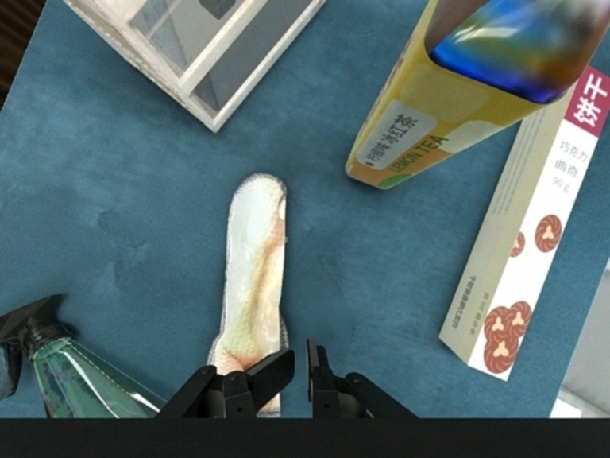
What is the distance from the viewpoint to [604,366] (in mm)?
305

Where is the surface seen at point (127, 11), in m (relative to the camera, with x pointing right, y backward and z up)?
(-0.096, -0.117, 0.117)

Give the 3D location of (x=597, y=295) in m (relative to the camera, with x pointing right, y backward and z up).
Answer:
(0.457, -0.338, -0.103)

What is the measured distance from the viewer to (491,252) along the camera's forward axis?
21.8 cm

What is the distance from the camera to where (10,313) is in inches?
8.83

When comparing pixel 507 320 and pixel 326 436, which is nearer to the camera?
pixel 326 436

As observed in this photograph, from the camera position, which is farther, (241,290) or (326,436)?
(241,290)

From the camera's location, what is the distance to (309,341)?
0.162 meters

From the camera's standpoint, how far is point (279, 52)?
242 mm

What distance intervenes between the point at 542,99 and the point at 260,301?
0.234m

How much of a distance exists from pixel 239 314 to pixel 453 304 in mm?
232

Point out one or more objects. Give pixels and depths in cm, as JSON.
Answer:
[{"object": "long white box", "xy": [568, 133], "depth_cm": 19.8}, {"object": "cream cloth", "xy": [260, 333], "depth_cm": 21.8}]

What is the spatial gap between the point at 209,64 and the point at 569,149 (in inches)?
12.93

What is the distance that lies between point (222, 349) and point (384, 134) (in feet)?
0.798

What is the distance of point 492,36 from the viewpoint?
0.068m

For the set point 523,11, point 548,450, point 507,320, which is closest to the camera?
point 548,450

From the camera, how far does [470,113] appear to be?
0.093 metres

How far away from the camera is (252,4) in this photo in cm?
17.4
